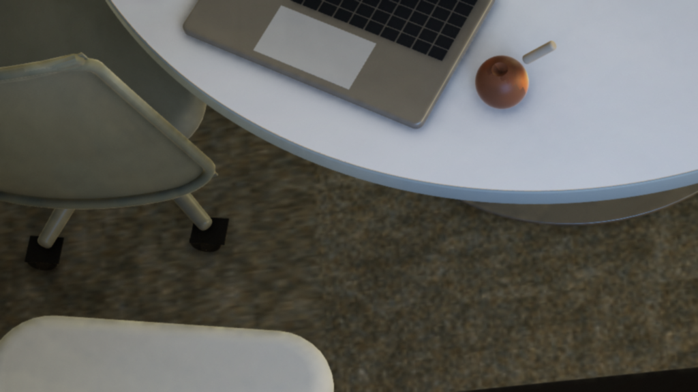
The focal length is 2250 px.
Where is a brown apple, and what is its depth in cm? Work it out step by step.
Position in the image: (507, 82)
Edges: (482, 63), (521, 101)
Size in the image = sqrt((521 - 482)**2 + (101 - 63)**2) = 54 px
Real size ~ 6.4 cm
Depth = focal length * real size / size in the image = 2250 * 6.4 / 54 = 266.7 cm
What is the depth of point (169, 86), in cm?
308.8
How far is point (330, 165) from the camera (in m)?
2.708
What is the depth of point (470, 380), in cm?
331.4
